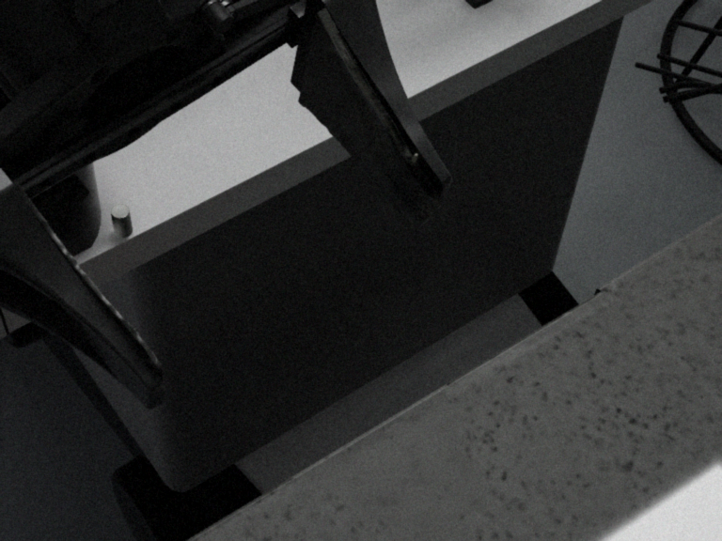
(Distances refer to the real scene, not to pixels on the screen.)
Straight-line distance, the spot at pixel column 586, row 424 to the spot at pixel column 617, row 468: 1.7 centimetres.
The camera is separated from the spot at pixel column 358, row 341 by 101.7 centimetres.
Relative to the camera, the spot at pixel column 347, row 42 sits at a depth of 38.1 centimetres.
